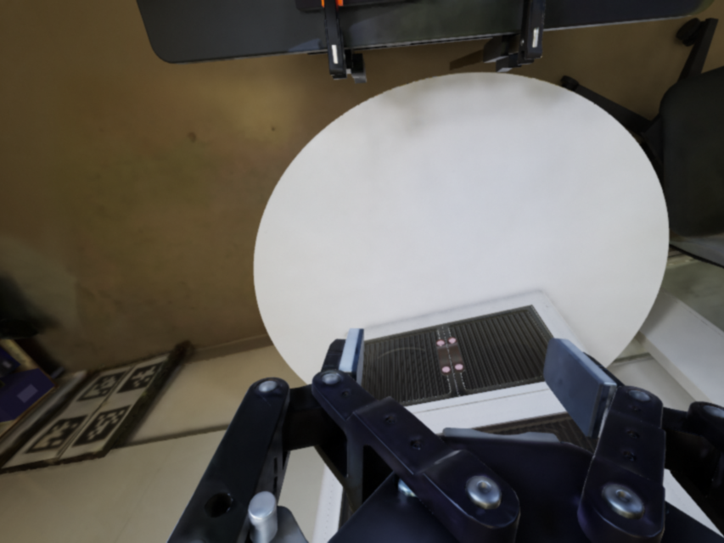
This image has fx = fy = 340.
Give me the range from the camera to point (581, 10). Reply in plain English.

Judging by eye, point (581, 10) is 0.362 metres from the camera.

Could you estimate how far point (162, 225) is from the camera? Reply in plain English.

Judging by eye, point (162, 225) is 1.546 metres from the camera.

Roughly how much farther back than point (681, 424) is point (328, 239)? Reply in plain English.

Subtracting the depth of point (681, 424) from that of point (328, 239) gives 0.634 metres.

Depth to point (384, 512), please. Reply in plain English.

Point (384, 512) lies at roughly 0.067 metres from the camera.

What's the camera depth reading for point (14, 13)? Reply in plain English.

From where the picture was taken, point (14, 13) is about 1.209 metres away.

